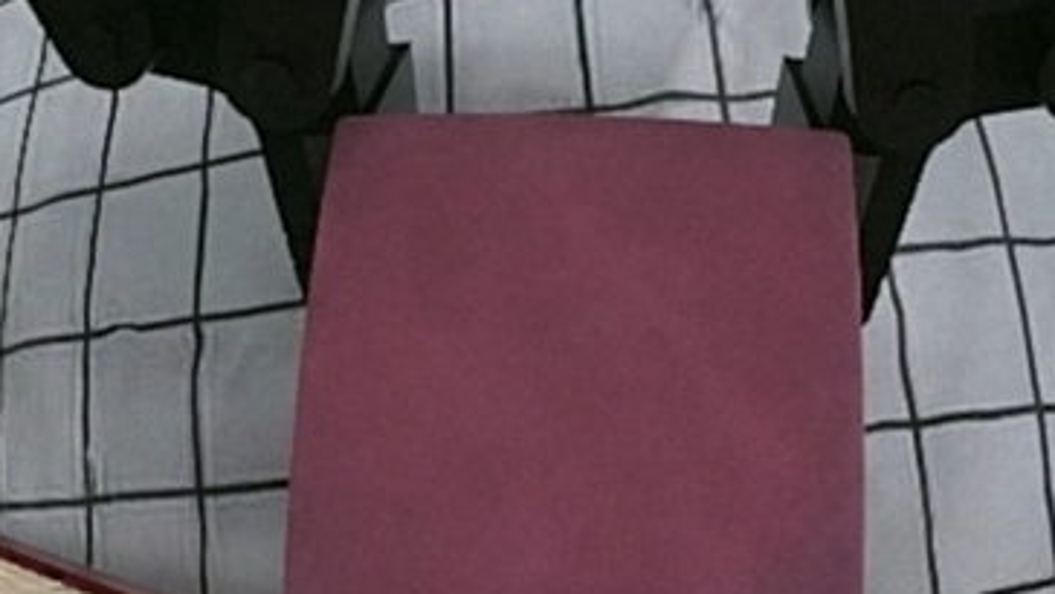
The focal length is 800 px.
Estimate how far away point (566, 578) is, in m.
0.065
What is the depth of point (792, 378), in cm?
6.9
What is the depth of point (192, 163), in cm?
20.7
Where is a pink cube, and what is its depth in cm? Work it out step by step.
Location: (679, 308)
Endpoints: (298, 378), (863, 398)
Size in pixels = sqrt((863 - 298)^2 + (398 - 378)^2) = 565 px
Real size: about 5.0 cm
Depth = focal length * real size / size in pixels = 800 * 5.0 / 565 = 7.1 cm
